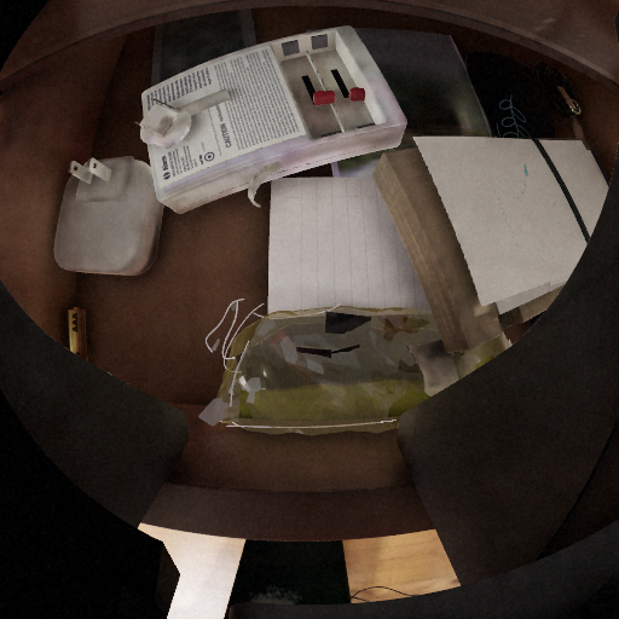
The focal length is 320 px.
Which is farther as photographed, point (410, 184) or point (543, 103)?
point (543, 103)

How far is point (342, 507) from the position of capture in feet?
0.26

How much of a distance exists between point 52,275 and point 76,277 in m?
0.02

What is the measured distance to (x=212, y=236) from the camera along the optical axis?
0.508ft

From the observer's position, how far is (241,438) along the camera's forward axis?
0.12m

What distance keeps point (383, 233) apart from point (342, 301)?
3.8 cm

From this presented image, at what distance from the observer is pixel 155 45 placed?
0.15 meters

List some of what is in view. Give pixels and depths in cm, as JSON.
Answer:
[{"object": "white rectangular box", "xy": [232, 143], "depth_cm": 11.2}, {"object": "small gold cylinder", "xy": [79, 340], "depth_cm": 14.6}, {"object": "white charger", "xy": [121, 238], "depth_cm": 13.0}]

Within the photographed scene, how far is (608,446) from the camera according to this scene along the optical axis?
23mm

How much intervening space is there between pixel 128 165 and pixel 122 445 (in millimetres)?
131

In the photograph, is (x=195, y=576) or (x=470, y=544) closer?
(x=470, y=544)

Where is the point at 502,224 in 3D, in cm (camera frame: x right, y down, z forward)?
(7.5, -3.3, 10.5)

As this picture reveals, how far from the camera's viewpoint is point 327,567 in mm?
223

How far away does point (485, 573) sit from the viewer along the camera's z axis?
0.04 m

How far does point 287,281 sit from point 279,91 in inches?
3.29

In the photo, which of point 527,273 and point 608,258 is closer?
point 608,258

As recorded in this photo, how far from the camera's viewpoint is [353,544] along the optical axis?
705 mm

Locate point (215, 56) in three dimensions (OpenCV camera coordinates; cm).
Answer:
(-5.8, -15.7, 14.8)
